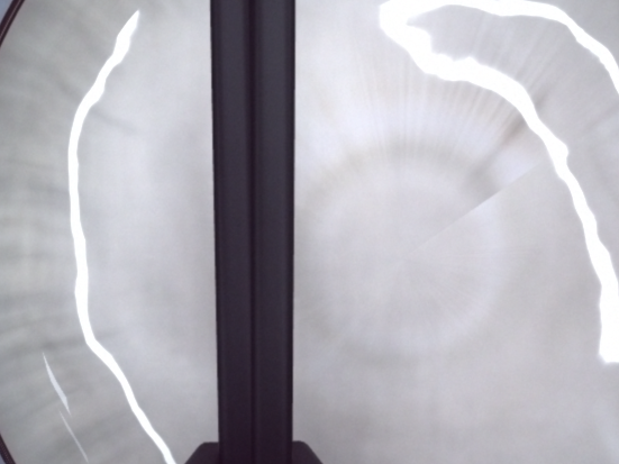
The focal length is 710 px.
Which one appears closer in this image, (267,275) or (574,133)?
(267,275)

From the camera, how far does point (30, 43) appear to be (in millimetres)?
137

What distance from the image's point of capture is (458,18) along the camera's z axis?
0.151 m

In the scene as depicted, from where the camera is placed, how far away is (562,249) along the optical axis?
155 mm

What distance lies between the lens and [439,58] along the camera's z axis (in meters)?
0.152

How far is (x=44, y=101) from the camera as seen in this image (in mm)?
145

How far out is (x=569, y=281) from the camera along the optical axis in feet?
0.511

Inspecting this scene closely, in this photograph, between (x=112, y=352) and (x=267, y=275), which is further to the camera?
(x=112, y=352)

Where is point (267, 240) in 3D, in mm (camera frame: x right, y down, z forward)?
(-5, 1, 92)

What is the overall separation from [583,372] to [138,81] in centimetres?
11.4

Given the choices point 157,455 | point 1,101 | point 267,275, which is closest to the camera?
point 267,275

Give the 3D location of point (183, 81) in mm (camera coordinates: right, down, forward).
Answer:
(-27, -32, 152)

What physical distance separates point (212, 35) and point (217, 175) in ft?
0.057

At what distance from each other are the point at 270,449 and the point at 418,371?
0.070 meters

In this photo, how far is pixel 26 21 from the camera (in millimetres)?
134

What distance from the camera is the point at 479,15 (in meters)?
0.150

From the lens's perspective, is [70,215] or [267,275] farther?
[70,215]

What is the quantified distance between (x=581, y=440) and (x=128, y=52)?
12.8 cm

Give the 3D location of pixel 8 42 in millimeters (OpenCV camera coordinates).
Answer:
(-57, -36, 133)

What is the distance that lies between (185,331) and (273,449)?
6.8 centimetres

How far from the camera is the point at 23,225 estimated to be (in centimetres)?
14.8

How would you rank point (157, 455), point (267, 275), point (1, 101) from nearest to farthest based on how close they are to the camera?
point (267, 275) < point (1, 101) < point (157, 455)

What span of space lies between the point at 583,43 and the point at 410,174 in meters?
0.043
